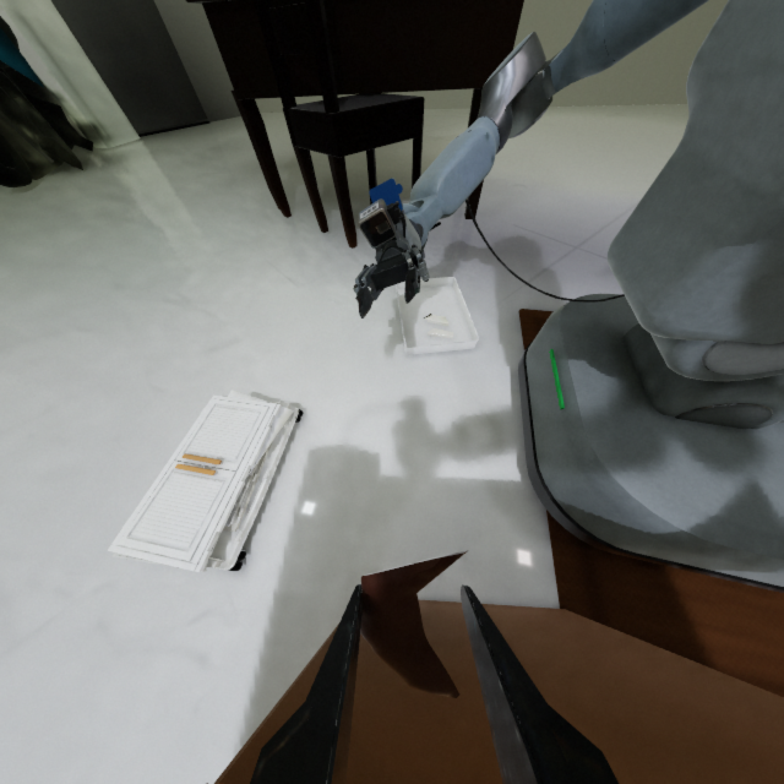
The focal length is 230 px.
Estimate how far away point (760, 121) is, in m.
0.186
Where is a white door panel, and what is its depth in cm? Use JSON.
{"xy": [240, 426], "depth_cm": 58.9}
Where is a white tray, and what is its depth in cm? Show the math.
Position in the image: (413, 315)
Opposite edges: (399, 320), (468, 311)
Span in pixels = sqrt((468 - 399)^2 + (320 - 311)^2) = 70 px
Real span: about 27.4 cm
Depth = focal length * real span / span in pixels = 230 * 27.4 / 70 = 90.0 cm
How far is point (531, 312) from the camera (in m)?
0.945
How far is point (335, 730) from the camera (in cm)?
4.0
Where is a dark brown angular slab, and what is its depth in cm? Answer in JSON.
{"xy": [385, 588], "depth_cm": 6.5}
